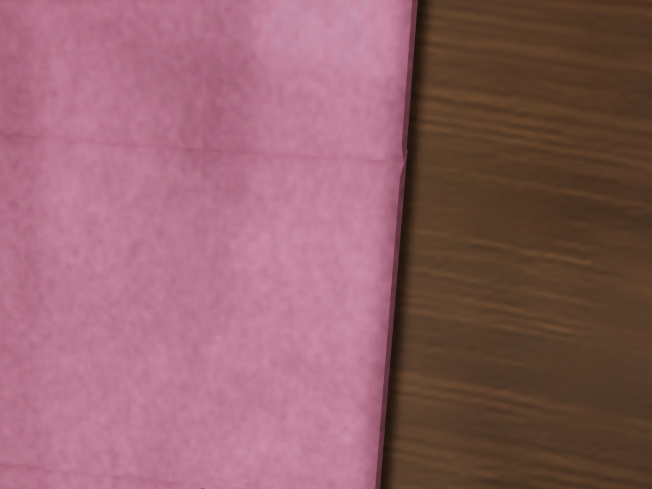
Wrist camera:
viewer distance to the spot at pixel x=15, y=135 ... 0.153 m
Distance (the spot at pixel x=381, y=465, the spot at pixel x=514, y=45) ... 0.097 m
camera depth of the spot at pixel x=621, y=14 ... 0.145 m
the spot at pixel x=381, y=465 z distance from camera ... 0.162 m
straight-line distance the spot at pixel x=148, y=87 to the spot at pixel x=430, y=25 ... 0.060 m
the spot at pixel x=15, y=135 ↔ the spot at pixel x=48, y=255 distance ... 0.027 m
